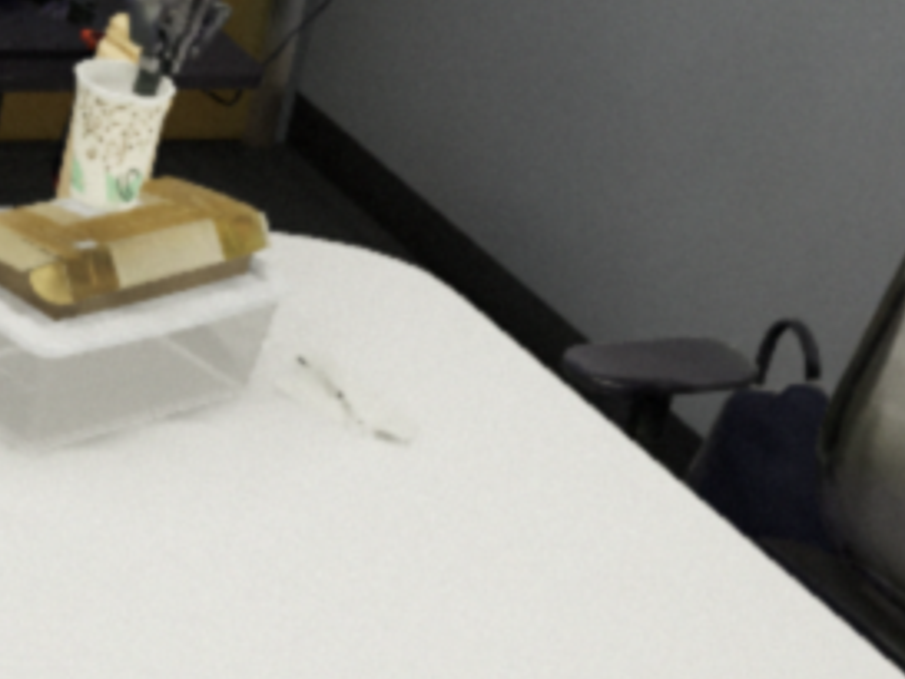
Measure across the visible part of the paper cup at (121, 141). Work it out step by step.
Actual span ≈ 13.3 cm
Edges: (117, 211), (126, 63)
Apparent span = √((126 − 117)² + (211 − 63)²) = 148 px
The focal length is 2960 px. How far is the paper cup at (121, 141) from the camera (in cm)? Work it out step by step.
Depth = focal length × actual span / apparent span = 2960 × 13.3 / 148 = 266.0 cm
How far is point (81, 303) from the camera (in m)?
2.666
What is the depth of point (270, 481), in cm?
270.8
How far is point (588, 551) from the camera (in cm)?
271.0
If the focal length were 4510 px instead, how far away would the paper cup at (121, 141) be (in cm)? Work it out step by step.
Depth = focal length × actual span / apparent span = 4510 × 13.3 / 148 = 405.3 cm
